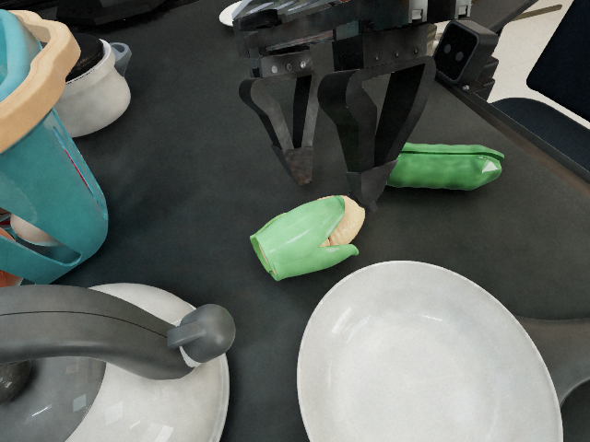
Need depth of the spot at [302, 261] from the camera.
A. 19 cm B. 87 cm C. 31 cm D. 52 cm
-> A
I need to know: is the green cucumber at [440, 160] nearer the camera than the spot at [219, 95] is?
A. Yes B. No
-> A
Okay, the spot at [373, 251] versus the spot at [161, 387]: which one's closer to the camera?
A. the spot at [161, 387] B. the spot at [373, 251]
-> A
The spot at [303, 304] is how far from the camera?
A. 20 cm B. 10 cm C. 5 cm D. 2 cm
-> A
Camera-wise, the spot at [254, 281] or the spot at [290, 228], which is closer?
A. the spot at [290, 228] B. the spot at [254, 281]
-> A
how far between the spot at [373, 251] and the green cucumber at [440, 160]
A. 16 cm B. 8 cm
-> B
